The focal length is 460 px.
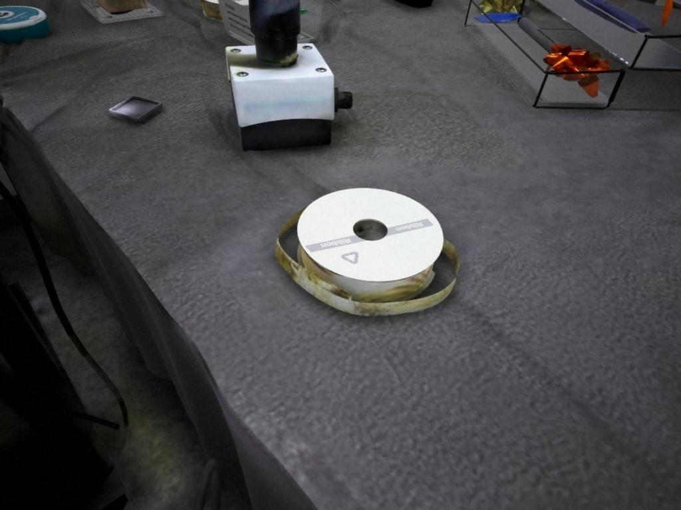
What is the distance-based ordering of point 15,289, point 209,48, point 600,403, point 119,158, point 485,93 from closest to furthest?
point 600,403 < point 119,158 < point 485,93 < point 209,48 < point 15,289

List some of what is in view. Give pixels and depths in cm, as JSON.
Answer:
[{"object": "marker", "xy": [533, 32], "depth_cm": 55.9}, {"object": "emergency stop box", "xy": [285, 105], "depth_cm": 33.6}, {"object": "small square tray", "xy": [139, 108], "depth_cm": 39.8}, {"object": "white ribbon spool", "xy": [378, 236], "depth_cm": 28.0}]

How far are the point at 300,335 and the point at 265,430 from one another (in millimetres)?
51

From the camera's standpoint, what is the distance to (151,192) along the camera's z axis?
0.31m

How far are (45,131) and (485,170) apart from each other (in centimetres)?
34.5

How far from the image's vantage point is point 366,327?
0.24m

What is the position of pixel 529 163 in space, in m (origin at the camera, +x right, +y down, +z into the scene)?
(0.150, -0.073, 0.367)

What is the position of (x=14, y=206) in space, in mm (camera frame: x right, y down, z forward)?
(-242, -36, 344)

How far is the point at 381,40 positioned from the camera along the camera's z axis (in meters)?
0.57

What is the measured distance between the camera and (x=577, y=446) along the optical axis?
0.635ft

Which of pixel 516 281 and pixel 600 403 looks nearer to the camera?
pixel 600 403

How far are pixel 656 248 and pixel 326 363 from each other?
227 millimetres

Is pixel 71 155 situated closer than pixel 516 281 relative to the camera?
No

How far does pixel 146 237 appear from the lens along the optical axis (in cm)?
27.8

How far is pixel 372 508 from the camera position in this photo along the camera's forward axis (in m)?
0.17

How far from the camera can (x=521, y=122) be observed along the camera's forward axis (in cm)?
42.1

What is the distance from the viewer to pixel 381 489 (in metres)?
0.18

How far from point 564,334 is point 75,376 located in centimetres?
106.4
